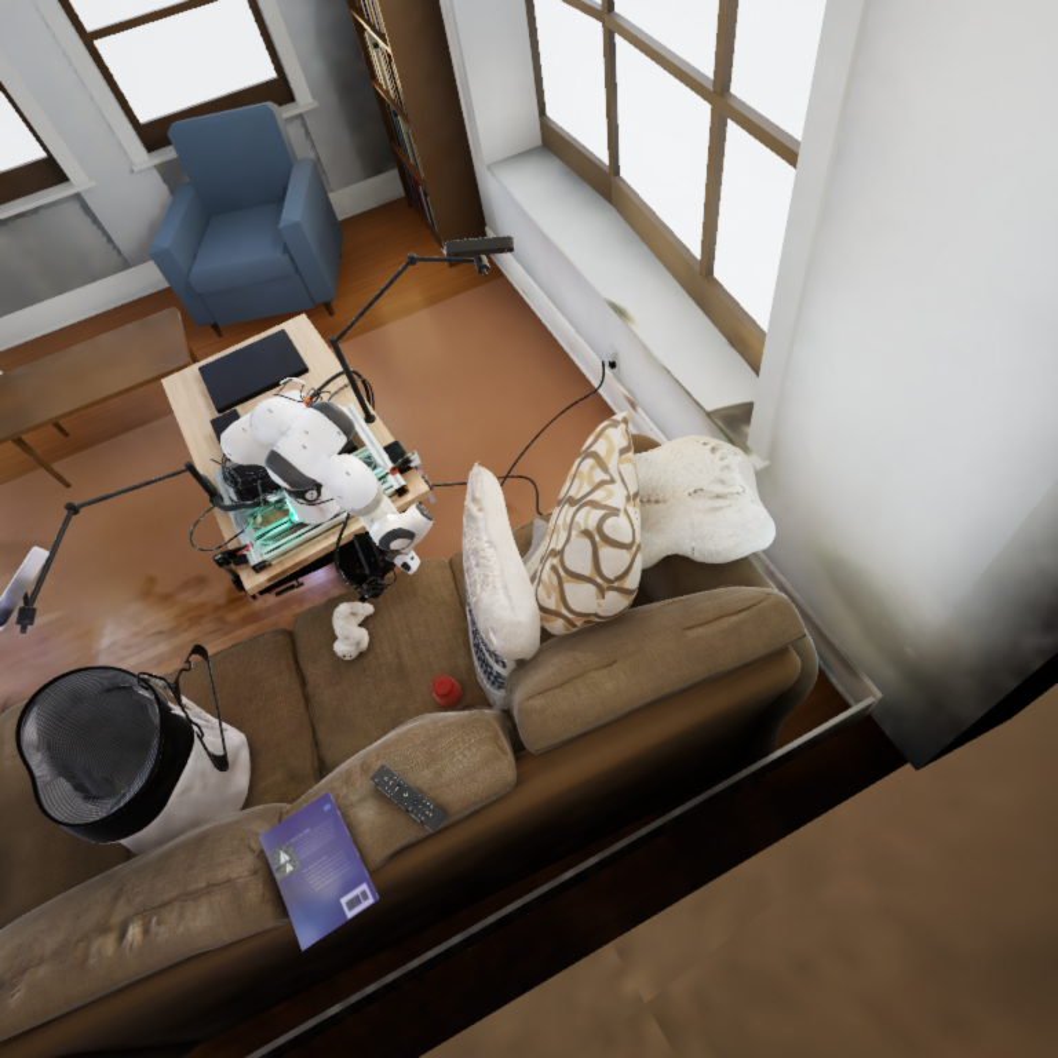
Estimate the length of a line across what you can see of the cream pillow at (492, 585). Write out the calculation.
Physical size ~ 17.1 cm
Opposite edges: (464, 588), (530, 582)
Apparent size = sqrt((530 - 464)**2 + (588 - 582)**2) = 66 px
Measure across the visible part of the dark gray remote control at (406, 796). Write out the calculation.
Physical size ~ 17.9 cm
Opposite edges: (376, 771), (440, 824)
Apparent size = sqrt((440 - 376)**2 + (824 - 771)**2) = 83 px
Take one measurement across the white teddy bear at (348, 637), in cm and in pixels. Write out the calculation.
Physical size ~ 17.8 cm
Opposite edges: (344, 659), (355, 602)
Apparent size = sqrt((355 - 344)**2 + (659 - 602)**2) = 58 px
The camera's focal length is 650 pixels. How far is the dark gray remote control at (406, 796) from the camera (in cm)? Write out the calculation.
Depth = focal length * physical size / apparent size = 650 * 17.9 / 83 = 140.2 cm
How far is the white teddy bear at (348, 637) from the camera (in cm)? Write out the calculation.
Depth = focal length * physical size / apparent size = 650 * 17.8 / 58 = 199.5 cm
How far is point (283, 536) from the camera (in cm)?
196.1
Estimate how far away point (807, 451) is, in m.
1.823
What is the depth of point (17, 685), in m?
2.680
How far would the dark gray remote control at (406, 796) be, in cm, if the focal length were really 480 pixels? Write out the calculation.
Depth = focal length * physical size / apparent size = 480 * 17.9 / 83 = 103.5 cm
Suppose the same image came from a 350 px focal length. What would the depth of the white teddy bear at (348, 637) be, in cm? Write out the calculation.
Depth = focal length * physical size / apparent size = 350 * 17.8 / 58 = 107.4 cm
